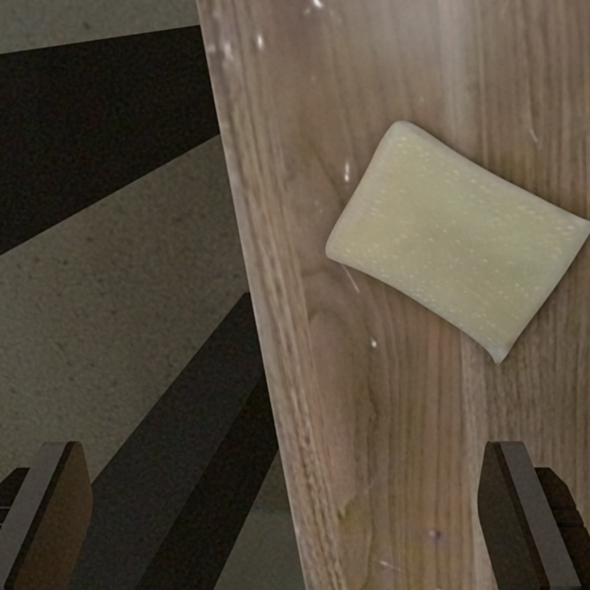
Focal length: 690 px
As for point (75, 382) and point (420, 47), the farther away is point (75, 382).
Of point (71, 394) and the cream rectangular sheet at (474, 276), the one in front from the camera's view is the cream rectangular sheet at (474, 276).
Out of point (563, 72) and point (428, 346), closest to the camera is point (563, 72).
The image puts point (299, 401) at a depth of 39.0 cm.
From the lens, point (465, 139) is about 30.9 cm away.
